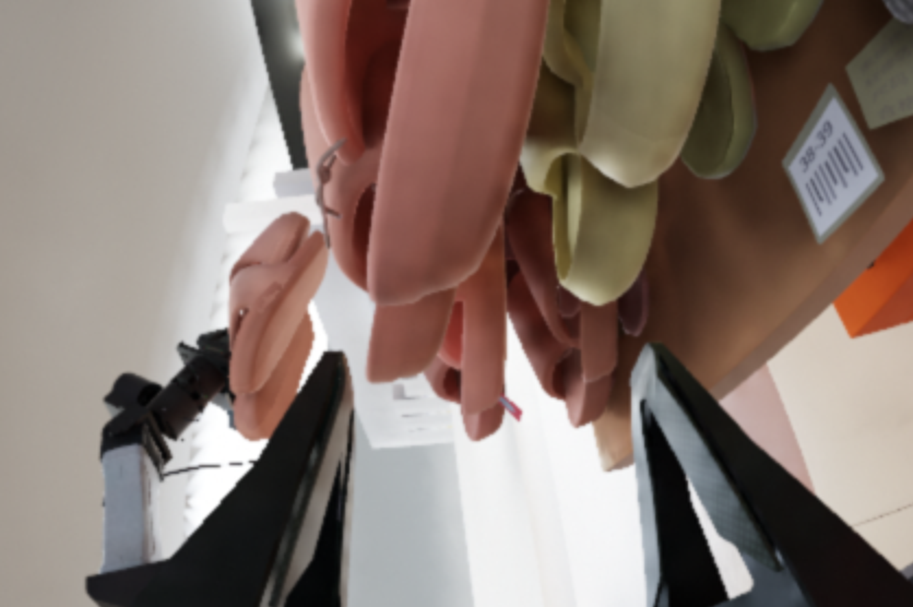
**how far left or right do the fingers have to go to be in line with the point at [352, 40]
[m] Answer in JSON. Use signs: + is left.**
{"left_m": 0.045}

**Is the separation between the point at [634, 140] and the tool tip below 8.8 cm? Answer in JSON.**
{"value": true}

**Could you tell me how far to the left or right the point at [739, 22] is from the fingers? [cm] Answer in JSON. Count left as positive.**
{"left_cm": -10.8}

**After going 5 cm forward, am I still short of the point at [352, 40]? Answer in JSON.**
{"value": true}

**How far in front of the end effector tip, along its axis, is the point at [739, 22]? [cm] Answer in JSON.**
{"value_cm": 12.8}

